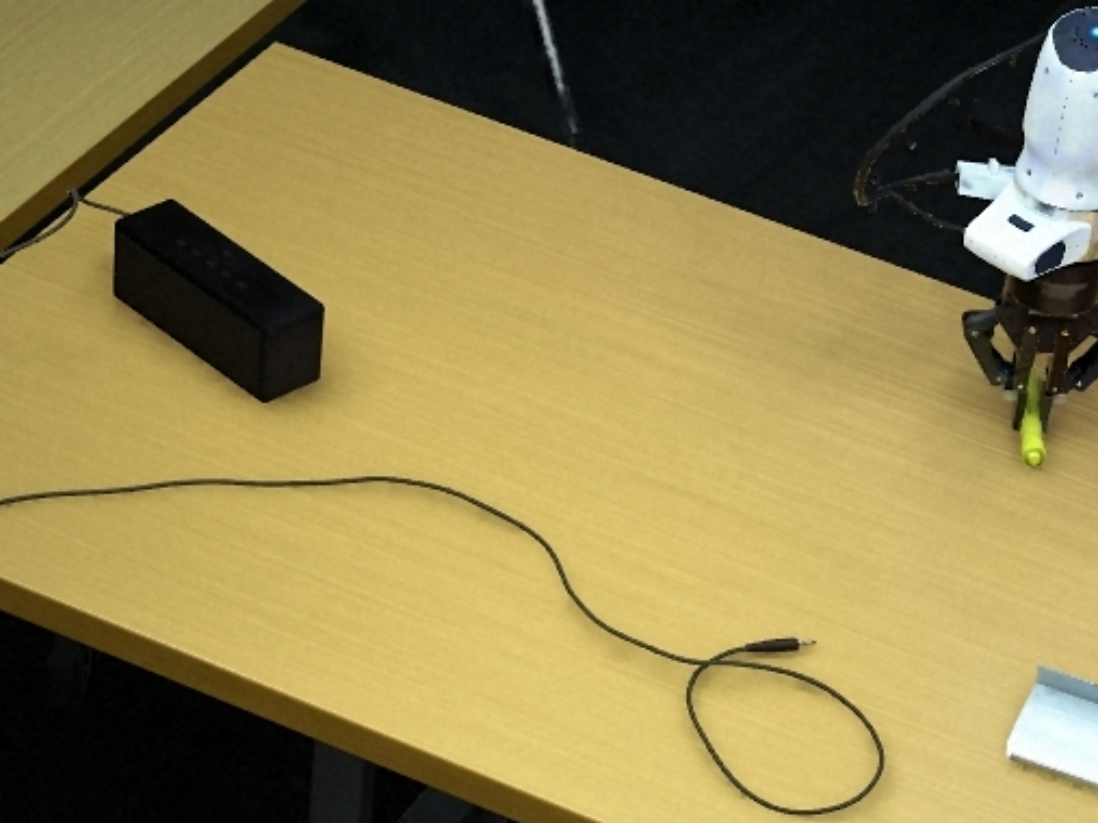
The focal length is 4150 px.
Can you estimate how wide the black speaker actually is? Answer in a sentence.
The real-world width of the black speaker is close to 9 cm.
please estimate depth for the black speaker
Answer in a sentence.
The camera sees the black speaker at a depth of 321 cm.
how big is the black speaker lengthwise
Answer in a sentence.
At full length, the black speaker measures close to 20 cm.
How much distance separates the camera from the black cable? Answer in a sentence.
Along the camera's viewing axis, the black cable is 304 cm out.
